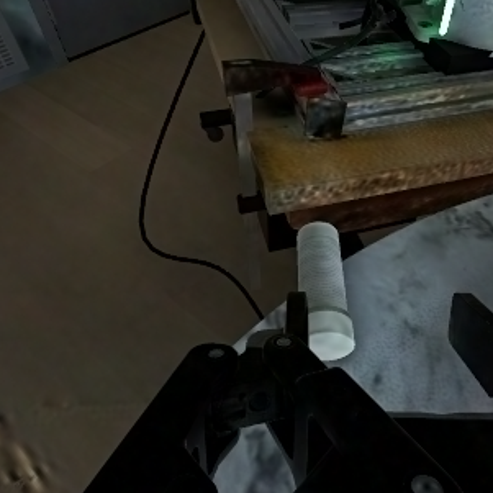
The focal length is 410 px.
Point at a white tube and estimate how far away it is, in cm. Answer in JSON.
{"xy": [320, 246], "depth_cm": 25.8}
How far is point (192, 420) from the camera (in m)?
0.085
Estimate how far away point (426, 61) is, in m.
0.471
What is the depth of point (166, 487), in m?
0.068
